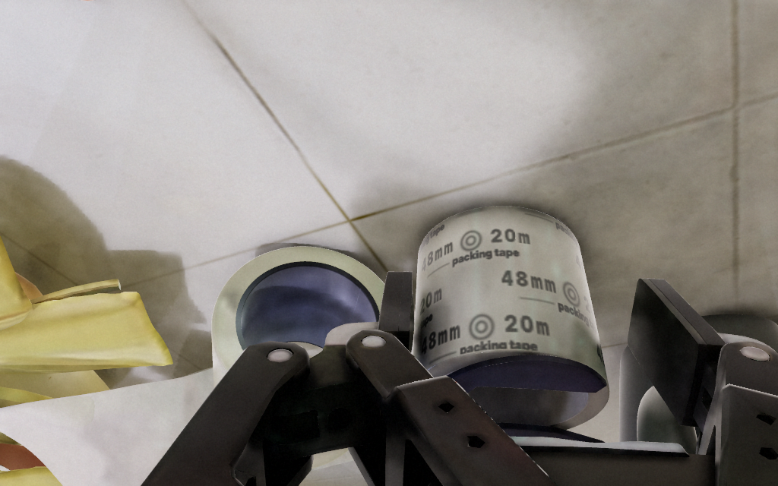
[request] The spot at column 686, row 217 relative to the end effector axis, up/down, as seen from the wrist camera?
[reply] Up: 2.1 cm
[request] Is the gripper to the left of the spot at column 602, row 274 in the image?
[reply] Yep
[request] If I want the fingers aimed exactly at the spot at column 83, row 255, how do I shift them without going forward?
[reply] Left: 14.4 cm, up: 0.1 cm
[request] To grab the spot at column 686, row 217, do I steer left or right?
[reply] Right
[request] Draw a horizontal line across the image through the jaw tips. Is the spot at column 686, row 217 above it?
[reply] Yep
